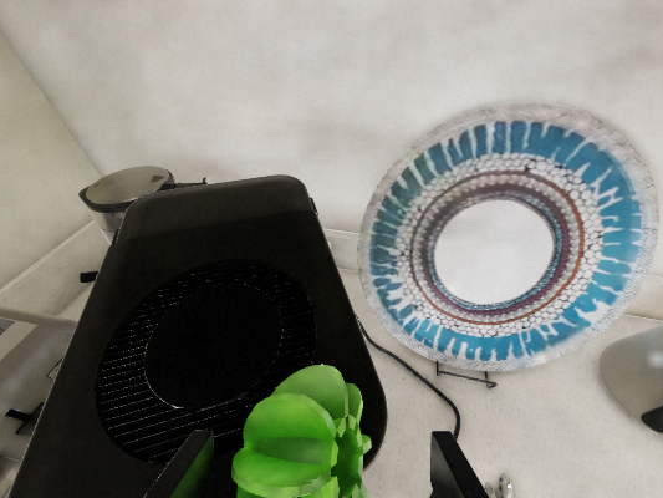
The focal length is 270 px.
| the black power cord at pixel (455, 410) depth from viewpoint (m) | 0.413 |
| the spot at pixel (404, 64) camera depth (m) | 0.350 |
| the blue patterned round tray at pixel (536, 264) range from camera (m) | 0.412 |
| the spot at pixel (178, 130) distance from lens (m) | 0.495 |
| the spot at pixel (557, 265) distance to camera (m) | 0.407 |
| the spot at pixel (530, 245) or the spot at pixel (85, 265) in front | spot at pixel (530, 245) |
| the spot at pixel (171, 435) depth value (m) | 0.129 |
